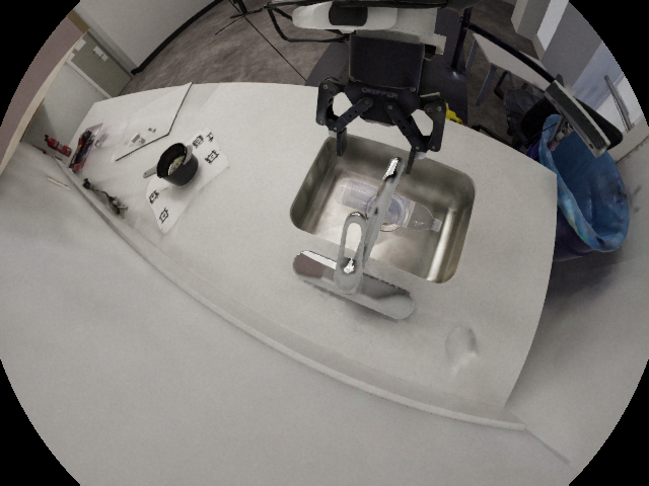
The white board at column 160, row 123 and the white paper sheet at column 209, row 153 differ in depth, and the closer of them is the white paper sheet.
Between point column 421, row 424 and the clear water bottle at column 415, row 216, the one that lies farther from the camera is the clear water bottle at column 415, row 216.
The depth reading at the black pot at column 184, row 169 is 538 mm.
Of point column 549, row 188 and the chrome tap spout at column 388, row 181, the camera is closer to the chrome tap spout at column 388, row 181.
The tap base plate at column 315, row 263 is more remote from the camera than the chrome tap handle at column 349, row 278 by 108 mm.
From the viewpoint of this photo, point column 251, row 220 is 526 mm away.
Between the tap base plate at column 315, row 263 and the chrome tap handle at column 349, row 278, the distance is 121 mm.
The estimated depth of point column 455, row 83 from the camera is 688 mm.
